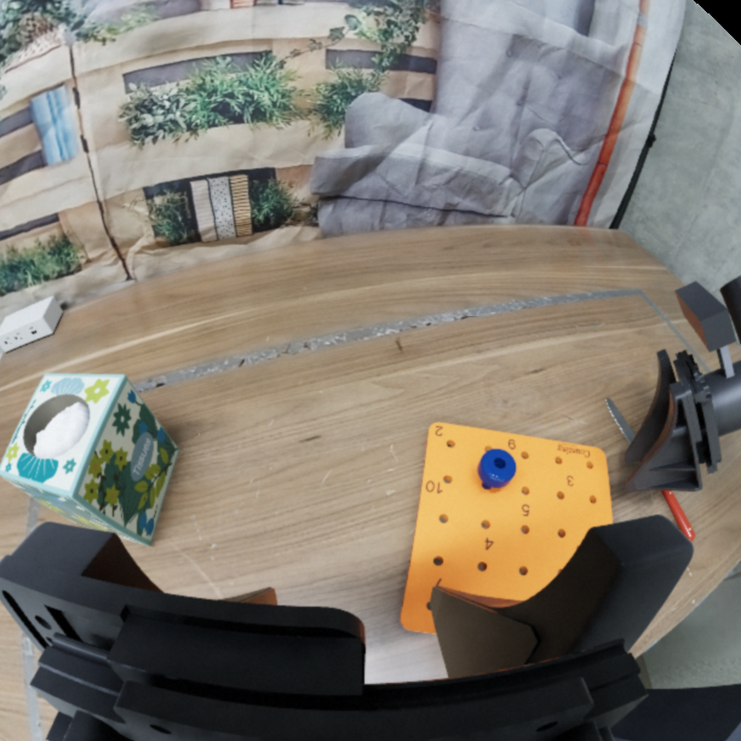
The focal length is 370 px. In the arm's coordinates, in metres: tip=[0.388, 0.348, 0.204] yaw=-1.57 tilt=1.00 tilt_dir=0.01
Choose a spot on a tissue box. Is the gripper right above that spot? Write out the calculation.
Tissue box: at (76, 446)
Where the gripper would land: (355, 617)
Offset right in the picture ≈ -0.209 m
Offset up in the picture ≈ 0.092 m
Picture right, in the arm's axes = (cos(yaw), sin(yaw)) = (cos(-1.57), sin(-1.57)) = (0.001, -1.000)
Picture up, in the arm's axes = (-sin(yaw), cos(yaw)) = (1.000, 0.001)
Move = offset right × picture right + offset up × picture up = -0.209 × (0.001, -1.000) + 0.092 × (1.000, 0.001) = (0.092, 0.209) m
Target = tip + move = (0.388, 0.348) + (0.092, 0.209) = (0.480, 0.557) m
Length of the move = √(0.092² + 0.209²) = 0.228 m
Lined up (within 0.02 m)? 0.228 ≥ 0.02, so no
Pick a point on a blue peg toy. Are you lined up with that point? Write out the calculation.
Blue peg toy: at (495, 465)
Where the gripper would land: (355, 617)
Offset right in the picture ≈ 0.127 m
Offset up in the picture ≈ 0.122 m
Picture right, in the arm's axes = (cos(yaw), sin(yaw)) = (cos(-1.57), sin(-1.57)) = (0.001, -1.000)
Picture up, in the arm's axes = (-sin(yaw), cos(yaw)) = (1.000, 0.001)
Move = offset right × picture right + offset up × picture up = 0.127 × (0.001, -1.000) + 0.122 × (1.000, 0.001) = (0.122, -0.127) m
Target = tip + move = (0.388, 0.348) + (0.122, -0.127) = (0.510, 0.221) m
Length of the move = √(0.122² + (-0.127)²) = 0.176 m
Lined up (within 0.02 m)? 0.176 ≥ 0.02, so no
